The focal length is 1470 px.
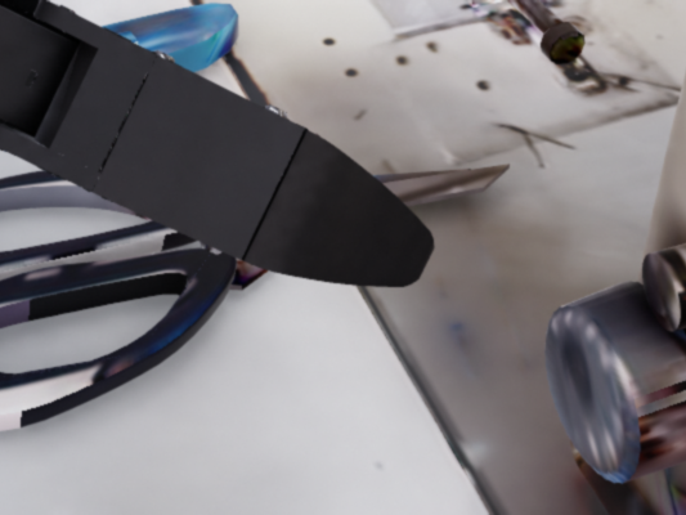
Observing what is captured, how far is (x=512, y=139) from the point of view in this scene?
1.487 ft

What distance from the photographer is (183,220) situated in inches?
10.29

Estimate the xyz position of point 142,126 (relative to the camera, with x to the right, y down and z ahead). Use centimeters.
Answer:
(-3.5, -2.3, 25.6)

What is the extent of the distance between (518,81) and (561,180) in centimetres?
5.1

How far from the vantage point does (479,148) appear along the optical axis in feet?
1.476

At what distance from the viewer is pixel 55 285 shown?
1.284ft

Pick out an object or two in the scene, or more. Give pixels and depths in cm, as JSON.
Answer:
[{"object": "sewing machine dial", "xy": [635, 371], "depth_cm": 29.0}]

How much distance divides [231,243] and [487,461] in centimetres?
12.2

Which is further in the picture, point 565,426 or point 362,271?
point 565,426

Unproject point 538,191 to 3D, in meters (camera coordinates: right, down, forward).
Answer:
(0.058, -0.020, 0.435)

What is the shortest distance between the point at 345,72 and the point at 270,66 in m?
0.024

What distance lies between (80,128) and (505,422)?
15.7 cm

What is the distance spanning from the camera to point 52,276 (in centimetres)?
39.4

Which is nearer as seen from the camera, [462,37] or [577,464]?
[577,464]

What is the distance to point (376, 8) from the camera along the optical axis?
0.506m

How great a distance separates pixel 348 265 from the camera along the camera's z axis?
0.286m

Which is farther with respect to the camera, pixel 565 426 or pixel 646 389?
pixel 565 426

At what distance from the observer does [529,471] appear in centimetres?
35.8
